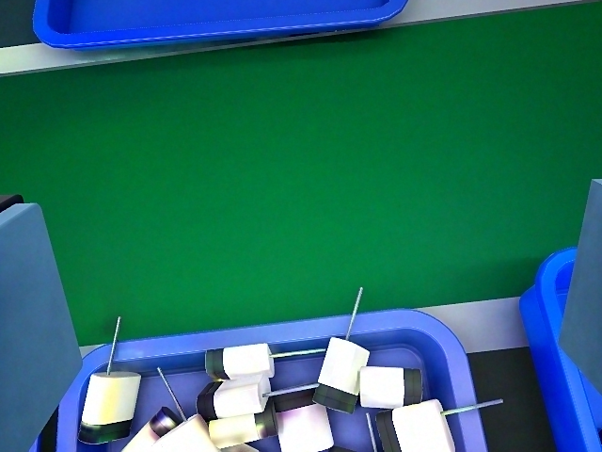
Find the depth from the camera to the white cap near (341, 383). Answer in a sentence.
From the lens, the white cap near (341, 383) is about 335 mm away.
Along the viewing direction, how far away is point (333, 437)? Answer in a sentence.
In camera coordinates, point (333, 437) has a depth of 364 mm.
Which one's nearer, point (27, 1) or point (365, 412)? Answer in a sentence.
Measured from the camera, the closer of point (27, 1) and point (365, 412) is point (365, 412).
